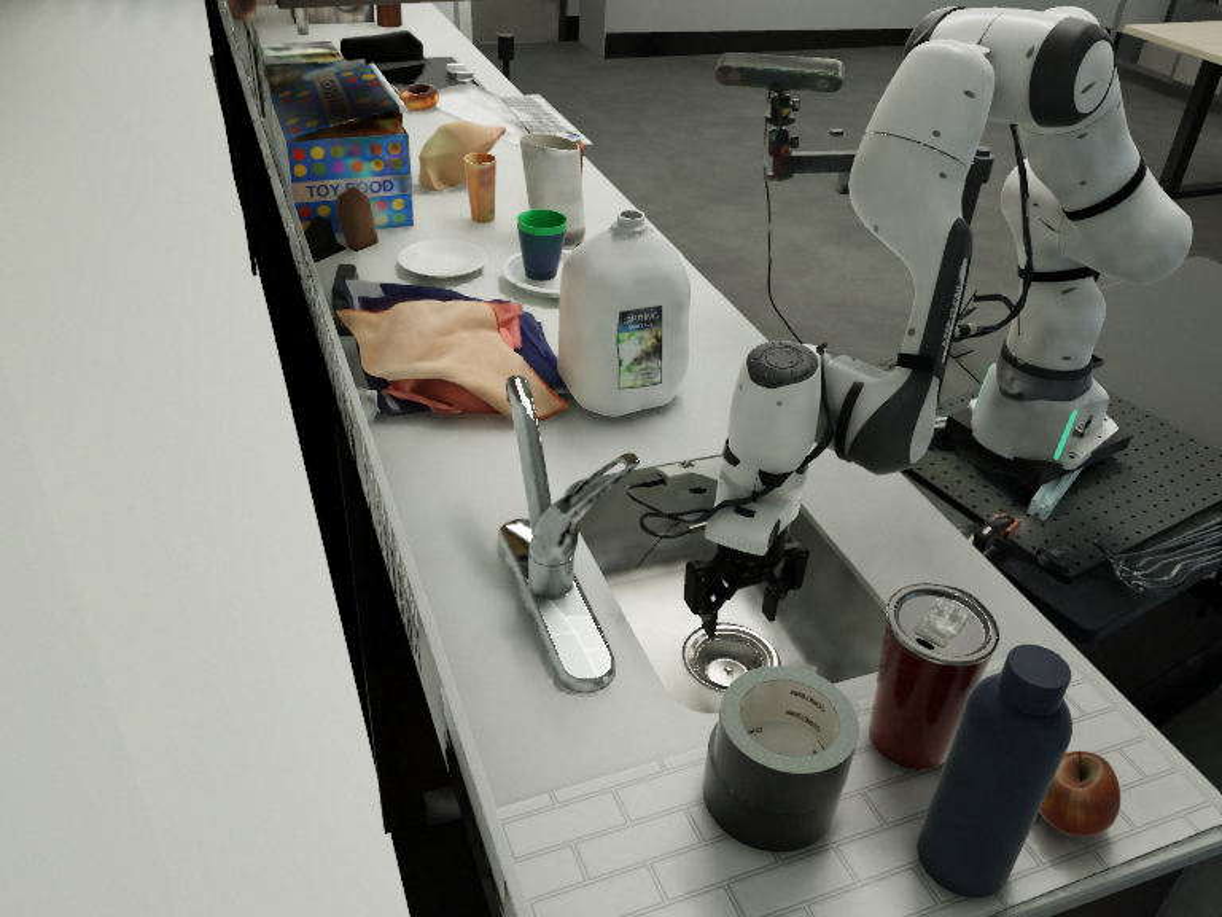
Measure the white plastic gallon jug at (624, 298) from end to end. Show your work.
Physical size: about 25.8 cm
Edges: (621, 415), (627, 208)
Size in pixels = sqrt((627 - 621)^2 + (415 - 208)^2) = 207 px
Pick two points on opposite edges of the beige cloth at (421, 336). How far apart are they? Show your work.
Physical size: about 26.7 cm
Edges: (339, 310), (536, 372)
Size in pixels = sqrt((536 - 339)^2 + (372 - 310)^2) = 207 px
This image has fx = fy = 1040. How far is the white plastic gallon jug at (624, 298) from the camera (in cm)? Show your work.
Depth = focal length * physical size / size in pixels = 1040 * 25.8 / 207 = 129.6 cm
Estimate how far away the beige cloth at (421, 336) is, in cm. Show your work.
Depth = focal length * physical size / size in pixels = 1040 * 26.7 / 207 = 134.1 cm
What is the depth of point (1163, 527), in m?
1.42
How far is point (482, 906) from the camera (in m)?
1.73
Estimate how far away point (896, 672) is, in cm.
86.0
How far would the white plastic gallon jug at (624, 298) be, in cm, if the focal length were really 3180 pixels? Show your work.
Depth = focal length * physical size / size in pixels = 3180 * 25.8 / 207 = 396.3 cm
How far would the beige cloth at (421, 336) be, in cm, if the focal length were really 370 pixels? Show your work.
Depth = focal length * physical size / size in pixels = 370 * 26.7 / 207 = 47.7 cm
